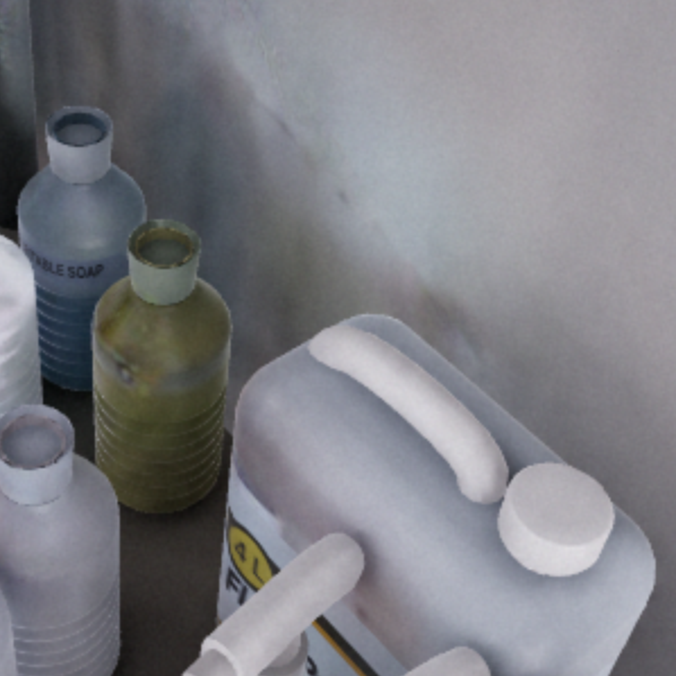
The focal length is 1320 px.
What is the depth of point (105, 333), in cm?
78.8
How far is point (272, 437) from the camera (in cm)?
61.0
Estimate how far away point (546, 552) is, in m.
0.531
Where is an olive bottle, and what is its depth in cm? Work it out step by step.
Pixel: (170, 410)
Opposite edges: (92, 393), (225, 397)
Size in pixels = sqrt((225 - 92)**2 + (397 - 393)**2) = 133 px
Real size ~ 8.4 cm
Depth = focal length * real size / size in pixels = 1320 * 8.4 / 133 = 83.4 cm
